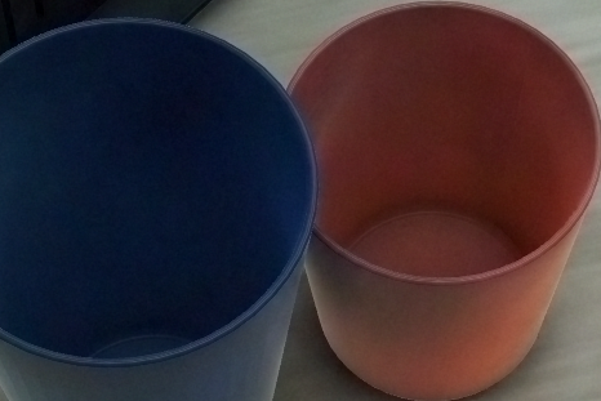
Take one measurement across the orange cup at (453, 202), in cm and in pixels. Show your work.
True size ≈ 9.9 cm
Edge pixels: (433, 1), (473, 394)
Size in pixels = √((473 - 433)² + (394 - 1)²) = 395 px
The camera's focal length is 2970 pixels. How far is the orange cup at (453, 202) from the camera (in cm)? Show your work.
Depth = focal length · true size / size in pixels = 2970 · 9.9 / 395 = 74.4 cm
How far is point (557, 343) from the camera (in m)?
0.742
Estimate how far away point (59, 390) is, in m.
0.628
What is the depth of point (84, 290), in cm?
72.2
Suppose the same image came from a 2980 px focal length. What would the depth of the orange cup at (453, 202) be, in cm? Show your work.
Depth = focal length · true size / size in pixels = 2980 · 9.9 / 395 = 74.7 cm
